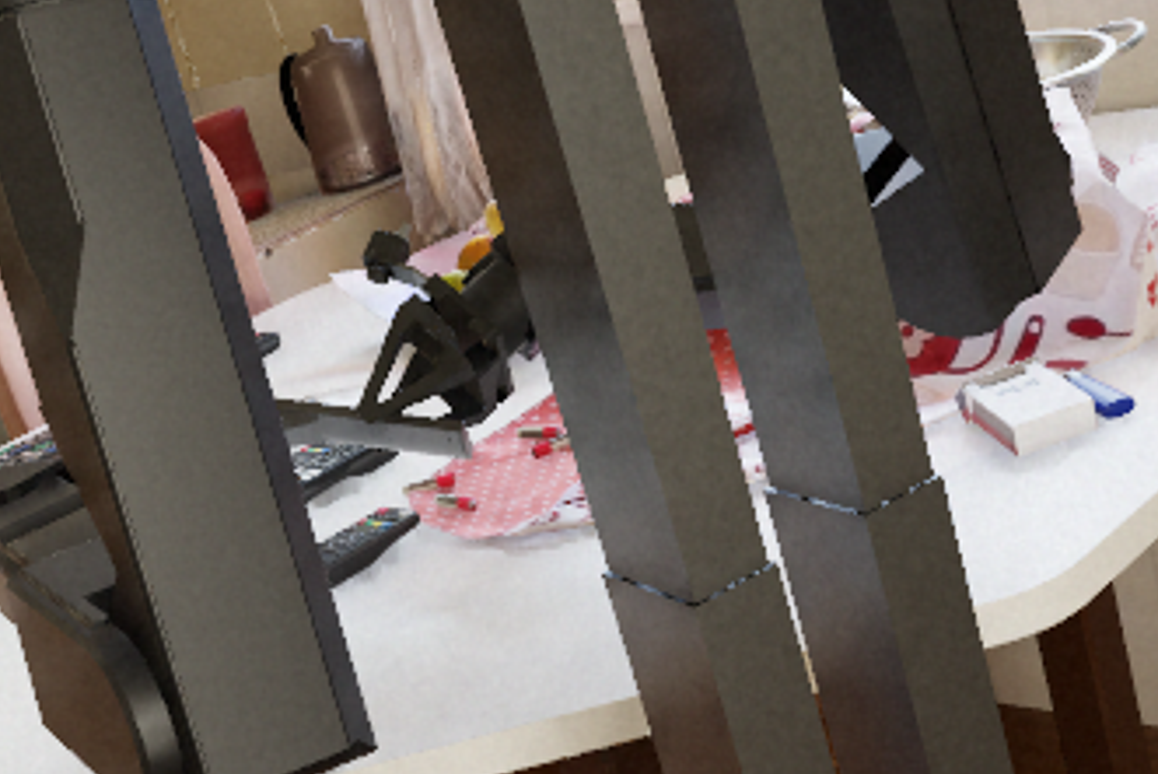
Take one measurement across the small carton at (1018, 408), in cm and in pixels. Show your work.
Real size ≈ 7.1 cm
Edge pixels: (976, 423), (1080, 388)
Size in the image = √((1080 - 976)² + (423 - 388)²) = 110 px
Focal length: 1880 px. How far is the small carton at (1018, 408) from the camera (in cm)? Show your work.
Depth = focal length · real size / size in the image = 1880 · 7.1 / 110 = 121.3 cm
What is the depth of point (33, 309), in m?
0.762
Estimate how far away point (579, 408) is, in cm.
81.6
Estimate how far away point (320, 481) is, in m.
1.574
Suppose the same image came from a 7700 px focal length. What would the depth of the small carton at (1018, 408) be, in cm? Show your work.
Depth = focal length · real size / size in the image = 7700 · 7.1 / 110 = 497.0 cm
